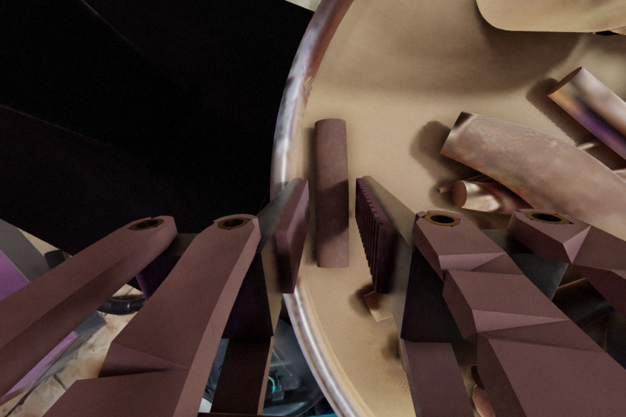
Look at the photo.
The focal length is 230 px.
The brown cylinder at (336, 226) has a width of 1.7 centimeters.
Physically, the brown cylinder at (336, 226) is about 7.4 centimeters in length.
